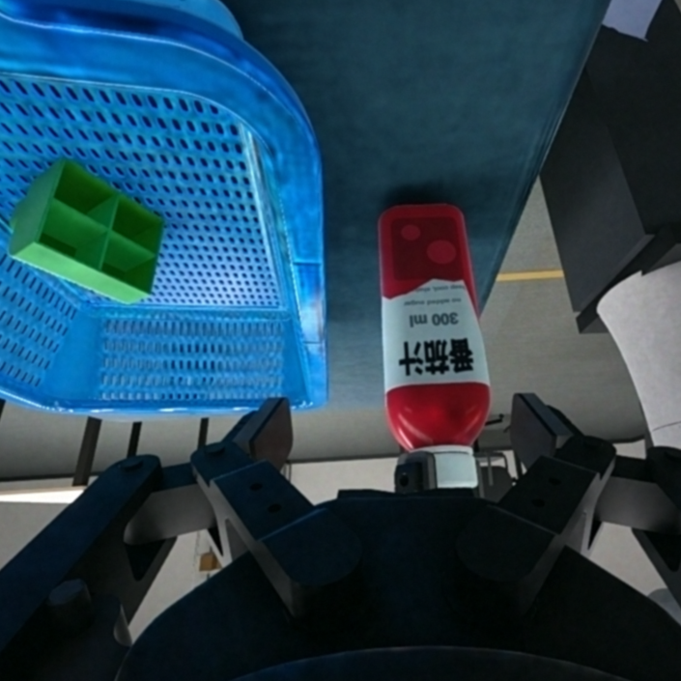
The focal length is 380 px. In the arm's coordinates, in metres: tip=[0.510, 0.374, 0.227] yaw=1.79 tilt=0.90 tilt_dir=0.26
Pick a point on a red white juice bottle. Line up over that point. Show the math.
Red white juice bottle: at (452, 373)
Where the gripper would land: (381, 109)
Gap right in the image: about 0.032 m
Gap up in the image: about -0.050 m
Image right, in the arm's axes = (cos(yaw), sin(yaw)) = (cos(1.79), sin(1.79)) = (-0.217, 0.976)
Image up, in the arm's axes = (-sin(yaw), cos(yaw)) = (-0.976, -0.217)
Move = gap right * image right + gap up * image up = 0.032 * (-0.217, 0.976) + (-0.050) * (-0.976, -0.217) = (0.042, 0.042) m
New position = tip + move = (0.510, 0.374) + (0.042, 0.042) = (0.552, 0.416) m
Distance to move = sqrt(0.042^2 + 0.042^2) = 0.059 m
Already lined up (within 0.02 m)? 0.059 >= 0.02, so no
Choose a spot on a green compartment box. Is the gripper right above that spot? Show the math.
Green compartment box: at (62, 227)
Where the gripper would land: (381, 109)
Gap right in the image: about -0.199 m
Gap up in the image: about -0.039 m
Image right, in the arm's axes = (cos(yaw), sin(yaw)) = (cos(1.79), sin(1.79)) = (-0.217, 0.976)
Image up, in the arm's axes = (-sin(yaw), cos(yaw)) = (-0.976, -0.217)
Move = gap right * image right + gap up * image up = -0.199 * (-0.217, 0.976) + (-0.039) * (-0.976, -0.217) = (0.081, -0.186) m
New position = tip + move = (0.510, 0.374) + (0.081, -0.186) = (0.591, 0.188) m
Distance to move = sqrt(0.081^2 + (-0.186)^2) = 0.203 m
Lined up (within 0.02 m)? 0.203 >= 0.02, so no
